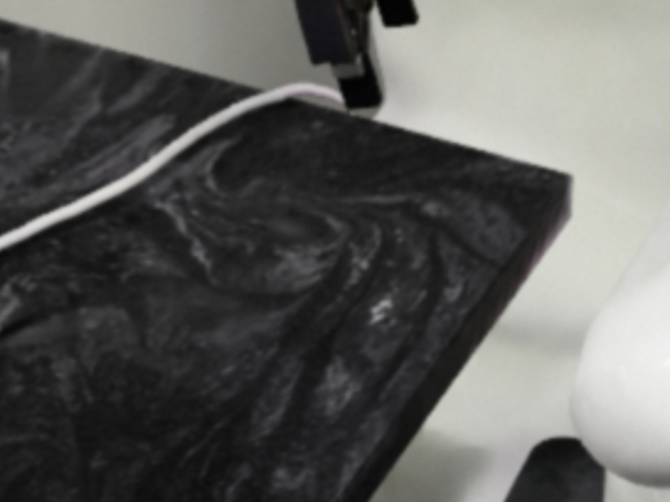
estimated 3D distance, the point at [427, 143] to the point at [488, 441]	29 centimeters
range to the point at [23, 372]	363 centimeters
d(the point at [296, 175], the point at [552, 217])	18 centimeters
